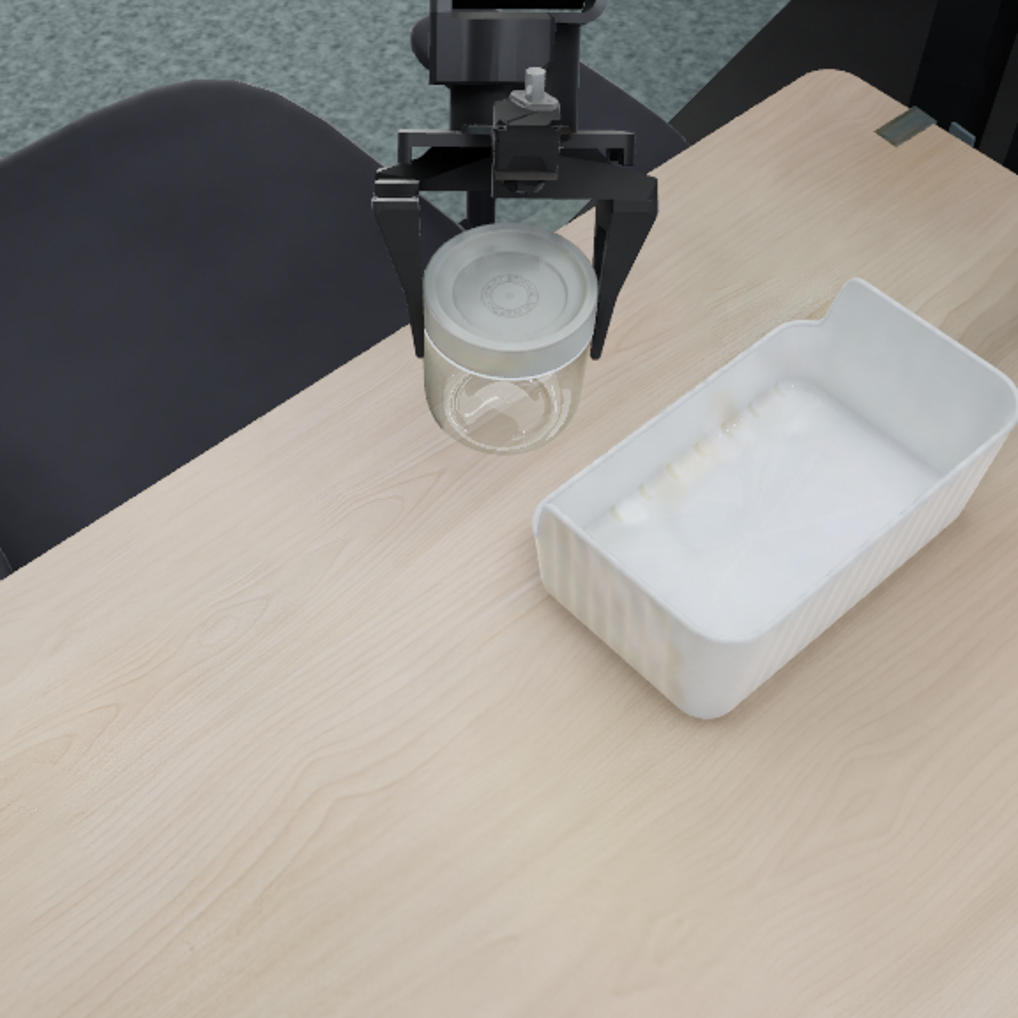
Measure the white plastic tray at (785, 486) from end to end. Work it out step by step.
Real size: about 24.7 cm
Edges: (599, 636), (950, 337)
Size in the image = sqrt((950 - 599)^2 + (636 - 337)^2) = 461 px
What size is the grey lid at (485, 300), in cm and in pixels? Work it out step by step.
Real size: about 7.7 cm
Edges: (424, 300), (596, 300)
Size in the image = 596 - 424 = 172 px
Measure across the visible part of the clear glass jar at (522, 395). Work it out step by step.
Real size: about 7.4 cm
Edges: (424, 392), (581, 397)
Size in the image = sqrt((581 - 424)^2 + (397 - 392)^2) = 157 px
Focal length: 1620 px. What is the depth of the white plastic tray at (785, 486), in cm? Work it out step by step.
Depth = focal length * real size / size in the image = 1620 * 24.7 / 461 = 86.8 cm
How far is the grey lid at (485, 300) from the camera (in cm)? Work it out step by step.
Depth = focal length * real size / size in the image = 1620 * 7.7 / 172 = 72.5 cm
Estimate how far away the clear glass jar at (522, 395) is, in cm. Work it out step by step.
Depth = focal length * real size / size in the image = 1620 * 7.4 / 157 = 76.4 cm
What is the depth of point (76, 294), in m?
1.239
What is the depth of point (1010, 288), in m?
0.995
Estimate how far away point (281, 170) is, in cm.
131.8
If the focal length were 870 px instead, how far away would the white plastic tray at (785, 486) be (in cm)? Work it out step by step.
Depth = focal length * real size / size in the image = 870 * 24.7 / 461 = 46.6 cm
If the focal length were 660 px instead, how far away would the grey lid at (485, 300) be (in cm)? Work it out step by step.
Depth = focal length * real size / size in the image = 660 * 7.7 / 172 = 29.5 cm
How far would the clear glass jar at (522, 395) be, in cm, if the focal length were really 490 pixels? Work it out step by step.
Depth = focal length * real size / size in the image = 490 * 7.4 / 157 = 23.1 cm
